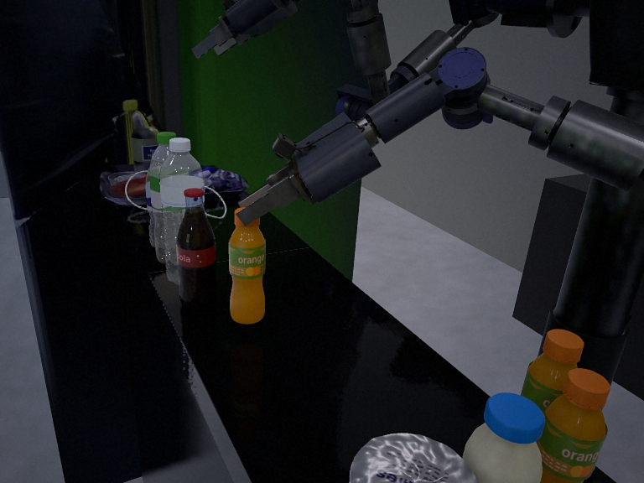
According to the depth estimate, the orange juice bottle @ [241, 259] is 0.649 meters from the camera.
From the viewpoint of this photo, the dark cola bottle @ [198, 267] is 0.736 meters away.
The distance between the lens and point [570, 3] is 0.997 meters.
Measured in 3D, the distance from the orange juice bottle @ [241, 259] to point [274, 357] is 0.140 meters.
